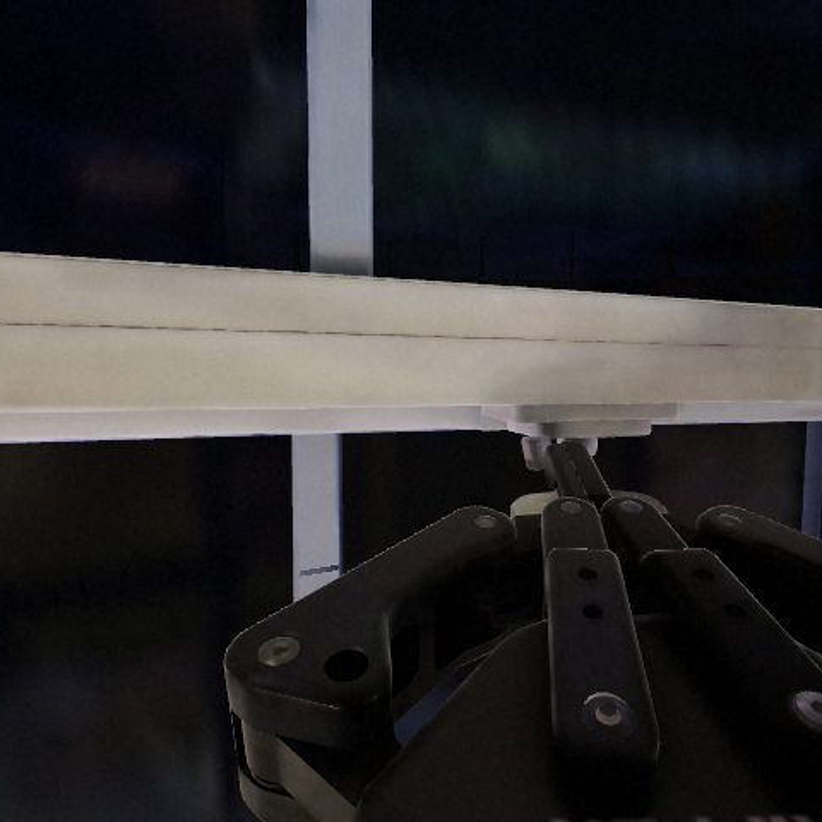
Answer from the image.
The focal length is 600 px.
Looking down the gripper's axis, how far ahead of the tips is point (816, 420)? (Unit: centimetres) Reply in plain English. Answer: Along the tool axis, point (816, 420) sits beyond the tool tip by 9.7 cm.
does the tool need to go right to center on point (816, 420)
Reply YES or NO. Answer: YES.
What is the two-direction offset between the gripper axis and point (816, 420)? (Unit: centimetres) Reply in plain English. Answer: To line the gripper up with point (816, 420) in its own frame, it should move 13.3 cm to the right and 2.2 cm down.
